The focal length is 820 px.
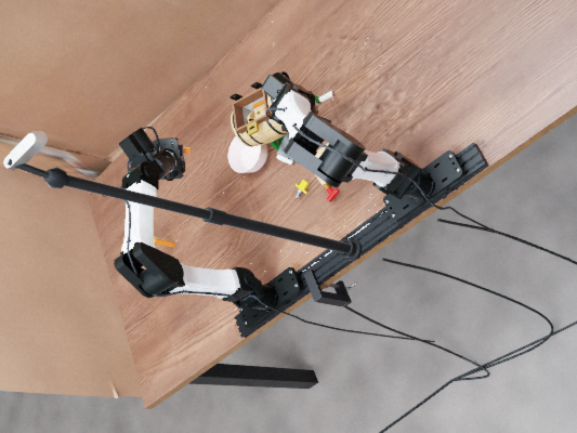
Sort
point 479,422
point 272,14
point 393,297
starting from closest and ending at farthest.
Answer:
point 272,14 → point 479,422 → point 393,297

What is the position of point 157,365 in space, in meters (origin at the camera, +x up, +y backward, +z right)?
(-0.431, -2.356, -0.379)

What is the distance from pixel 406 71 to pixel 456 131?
0.219 m

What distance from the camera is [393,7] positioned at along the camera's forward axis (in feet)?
6.743

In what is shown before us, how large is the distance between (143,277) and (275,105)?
0.474m

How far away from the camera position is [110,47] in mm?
2238

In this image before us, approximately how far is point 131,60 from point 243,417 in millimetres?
1466

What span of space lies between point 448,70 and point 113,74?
970mm

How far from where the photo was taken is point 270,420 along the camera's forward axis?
301.1 cm

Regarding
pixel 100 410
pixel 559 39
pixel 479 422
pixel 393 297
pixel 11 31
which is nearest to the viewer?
pixel 559 39

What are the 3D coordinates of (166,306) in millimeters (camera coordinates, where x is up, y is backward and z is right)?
(-264, -2378, -357)

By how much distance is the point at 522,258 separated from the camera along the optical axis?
2514 millimetres

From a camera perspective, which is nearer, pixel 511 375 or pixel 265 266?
pixel 265 266

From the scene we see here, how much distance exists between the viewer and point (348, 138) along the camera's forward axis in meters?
1.525

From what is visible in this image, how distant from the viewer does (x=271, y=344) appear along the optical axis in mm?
3074

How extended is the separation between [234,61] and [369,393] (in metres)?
1.199

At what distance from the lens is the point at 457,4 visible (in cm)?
193.7

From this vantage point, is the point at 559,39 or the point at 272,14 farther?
the point at 272,14

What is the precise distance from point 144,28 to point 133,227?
2.283 ft

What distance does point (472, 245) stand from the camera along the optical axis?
2627 mm

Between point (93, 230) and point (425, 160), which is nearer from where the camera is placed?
point (425, 160)

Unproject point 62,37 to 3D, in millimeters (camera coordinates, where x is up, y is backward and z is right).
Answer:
(474, -2148, -598)

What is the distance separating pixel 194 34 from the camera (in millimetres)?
2305
